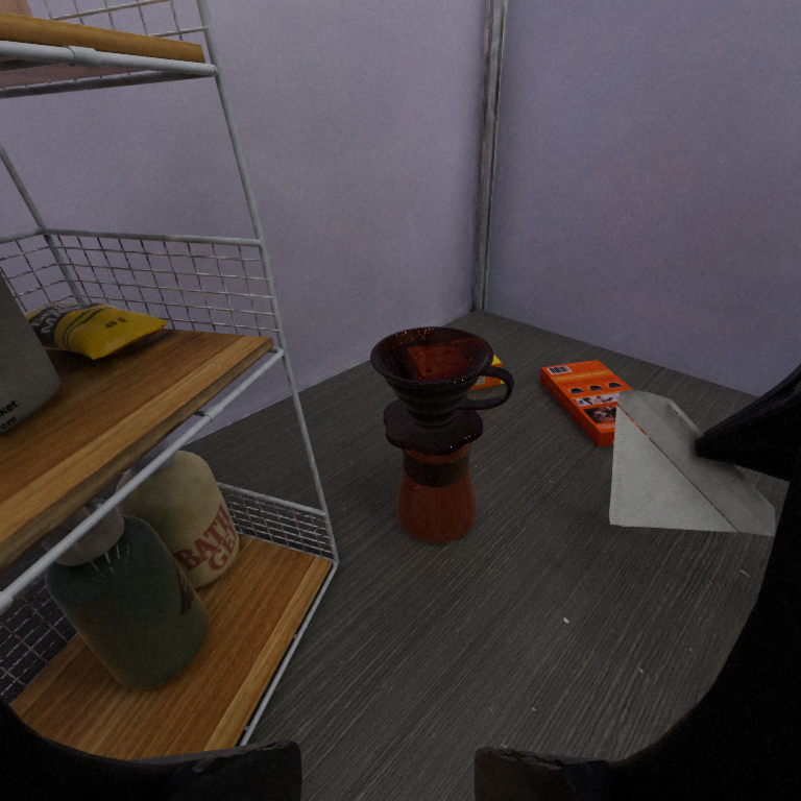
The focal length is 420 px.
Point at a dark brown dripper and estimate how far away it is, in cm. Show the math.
Location: (433, 361)
Edges: (433, 326), (458, 450)
Size in the image = sqrt((458 - 433)**2 + (450 - 326)**2) = 126 px
Physical size ~ 12.2 cm
Depth = focal length * physical size / size in the image = 420 * 12.2 / 126 = 40.7 cm
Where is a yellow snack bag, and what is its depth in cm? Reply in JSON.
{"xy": [75, 331], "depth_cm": 26.3}
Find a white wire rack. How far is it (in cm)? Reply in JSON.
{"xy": [75, 54], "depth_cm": 14.9}
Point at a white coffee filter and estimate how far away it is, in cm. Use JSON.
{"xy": [632, 450], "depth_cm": 36.0}
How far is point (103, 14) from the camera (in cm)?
41.4
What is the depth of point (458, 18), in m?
0.693
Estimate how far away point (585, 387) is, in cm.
63.5
